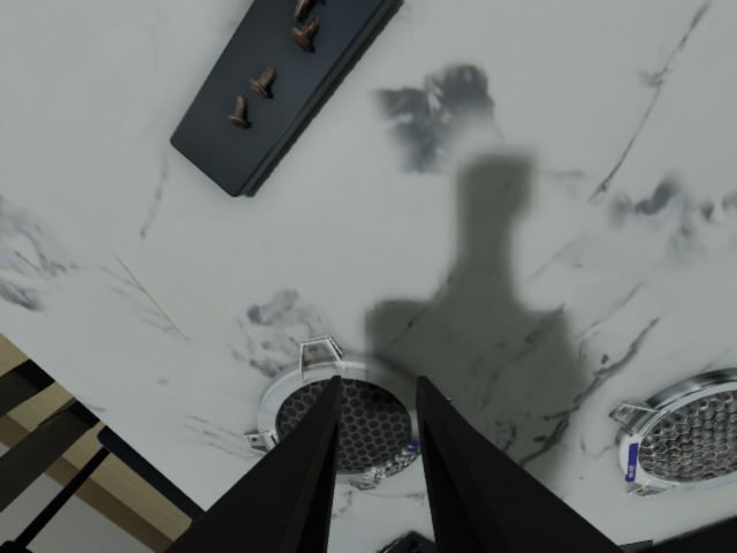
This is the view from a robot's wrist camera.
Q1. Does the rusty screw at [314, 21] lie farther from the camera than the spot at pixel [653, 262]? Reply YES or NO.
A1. NO

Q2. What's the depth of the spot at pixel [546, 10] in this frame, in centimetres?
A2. 10 centimetres

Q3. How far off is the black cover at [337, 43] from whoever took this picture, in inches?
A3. 4 inches

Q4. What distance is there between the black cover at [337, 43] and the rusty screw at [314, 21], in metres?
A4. 0.01 metres

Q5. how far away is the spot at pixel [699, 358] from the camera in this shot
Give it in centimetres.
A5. 16 centimetres

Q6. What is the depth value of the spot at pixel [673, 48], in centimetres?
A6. 11 centimetres

